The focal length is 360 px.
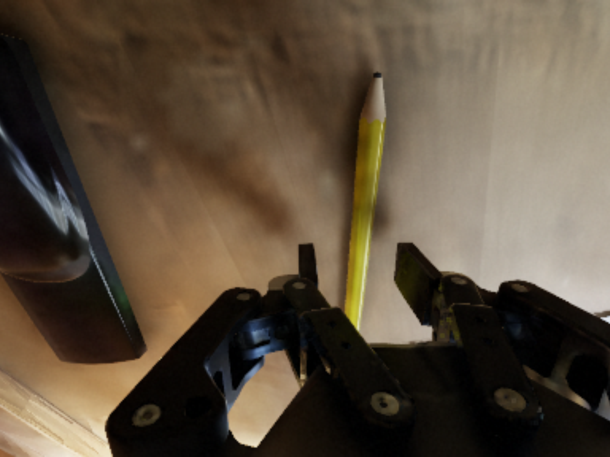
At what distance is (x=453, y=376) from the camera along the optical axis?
0.09 meters

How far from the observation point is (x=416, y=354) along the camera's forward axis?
0.09 meters

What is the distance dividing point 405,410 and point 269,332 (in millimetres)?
57

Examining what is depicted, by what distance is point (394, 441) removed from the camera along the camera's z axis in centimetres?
6.6

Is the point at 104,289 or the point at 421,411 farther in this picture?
the point at 104,289

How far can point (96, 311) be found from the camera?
0.602 feet

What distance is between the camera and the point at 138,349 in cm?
21.4

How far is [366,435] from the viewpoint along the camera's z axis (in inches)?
2.68

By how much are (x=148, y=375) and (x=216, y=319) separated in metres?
0.03

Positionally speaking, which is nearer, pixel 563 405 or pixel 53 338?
pixel 563 405

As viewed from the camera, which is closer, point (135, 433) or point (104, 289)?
point (135, 433)

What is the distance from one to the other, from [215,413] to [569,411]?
7.5cm

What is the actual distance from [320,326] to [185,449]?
4.0cm

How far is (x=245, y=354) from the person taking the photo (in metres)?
0.12

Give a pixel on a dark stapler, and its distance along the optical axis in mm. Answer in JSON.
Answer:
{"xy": [2, 162], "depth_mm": 118}

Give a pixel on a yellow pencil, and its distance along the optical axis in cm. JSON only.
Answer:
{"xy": [367, 184], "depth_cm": 14.8}

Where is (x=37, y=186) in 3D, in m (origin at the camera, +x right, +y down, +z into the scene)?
(-0.095, -0.015, 0.128)

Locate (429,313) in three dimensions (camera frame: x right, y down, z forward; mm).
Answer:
(49, 33, 138)

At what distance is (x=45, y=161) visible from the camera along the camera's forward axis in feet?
0.42
